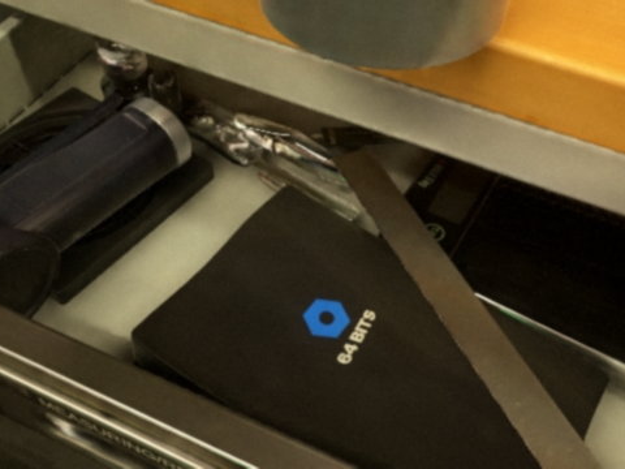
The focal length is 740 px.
- The flat strip @ (516, 374) is how far from the camera? Use cm.
- 35.4 centimetres or so.
- how far is it the flat strip @ (516, 374) to the point at (461, 267)
Use cm.
- Somewhere around 7.0 centimetres.
- Depth estimate for the point at (322, 300), please. Use cm.
- Somewhere near 37.1 centimetres.
- What is the distance between the camera and the point at (568, 360)? Use cm.
- Somewhere near 36.5 centimetres.
- I want to know how far the point at (379, 457) is from the camera. Use cm.
- That's 32.1 centimetres.
